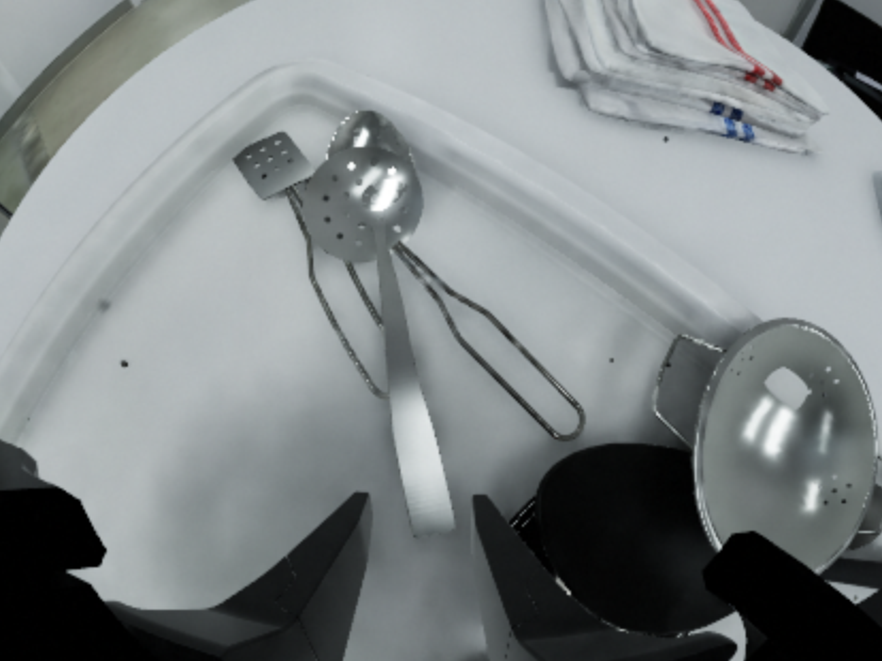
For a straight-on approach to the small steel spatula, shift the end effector eight centimetres to the left and nine centimetres up.
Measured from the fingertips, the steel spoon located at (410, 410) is four centimetres away.
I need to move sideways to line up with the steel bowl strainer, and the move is thirteen centimetres to the right.
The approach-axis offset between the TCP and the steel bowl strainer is two centimetres.
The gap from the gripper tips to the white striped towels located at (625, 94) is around twenty-three centimetres.
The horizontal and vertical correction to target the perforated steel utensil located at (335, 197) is four centimetres to the left and eight centimetres up.
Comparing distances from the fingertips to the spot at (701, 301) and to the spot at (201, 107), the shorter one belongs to the spot at (701, 301).
